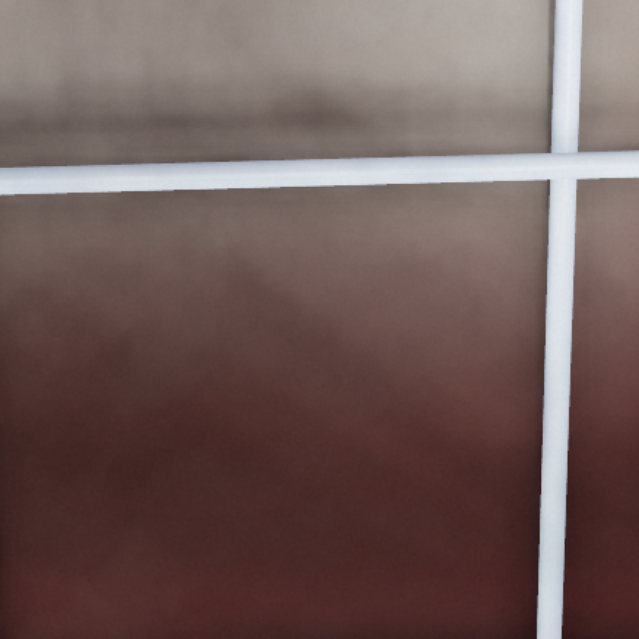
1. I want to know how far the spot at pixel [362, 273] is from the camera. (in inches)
Depth: 5.4 inches.
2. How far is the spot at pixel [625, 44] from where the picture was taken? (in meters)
Depth: 0.132 meters.
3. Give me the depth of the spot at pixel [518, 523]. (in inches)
Somewhere near 5.7 inches.
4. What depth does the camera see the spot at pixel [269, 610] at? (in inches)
About 5.8 inches from the camera.
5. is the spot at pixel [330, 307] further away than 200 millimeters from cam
nope
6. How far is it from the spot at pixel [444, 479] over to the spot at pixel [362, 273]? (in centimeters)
2.0 centimeters
